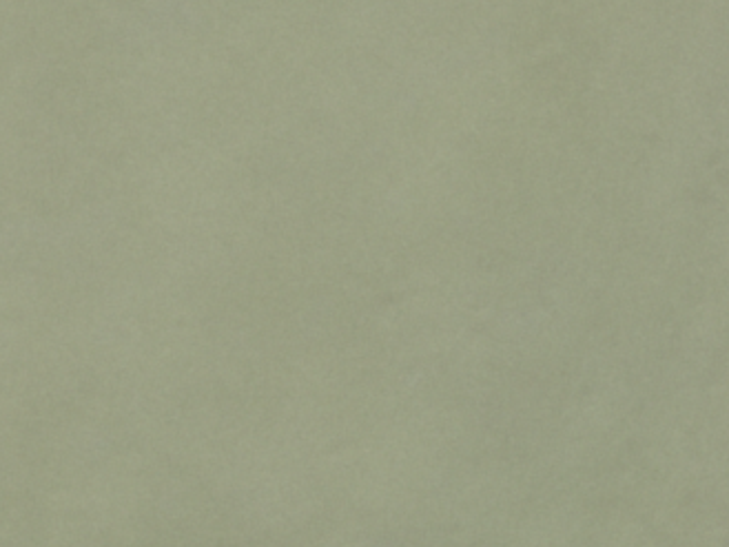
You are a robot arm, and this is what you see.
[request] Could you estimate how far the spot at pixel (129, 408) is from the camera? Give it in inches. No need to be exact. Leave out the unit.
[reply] 7
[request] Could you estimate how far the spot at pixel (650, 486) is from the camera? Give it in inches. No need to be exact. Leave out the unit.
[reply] 10
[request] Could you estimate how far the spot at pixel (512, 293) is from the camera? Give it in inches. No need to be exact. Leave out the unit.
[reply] 8
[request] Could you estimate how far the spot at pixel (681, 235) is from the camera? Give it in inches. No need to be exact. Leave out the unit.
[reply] 9
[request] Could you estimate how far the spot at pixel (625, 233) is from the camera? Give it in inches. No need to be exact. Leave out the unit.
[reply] 9
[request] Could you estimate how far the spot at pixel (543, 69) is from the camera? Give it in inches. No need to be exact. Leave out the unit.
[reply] 8
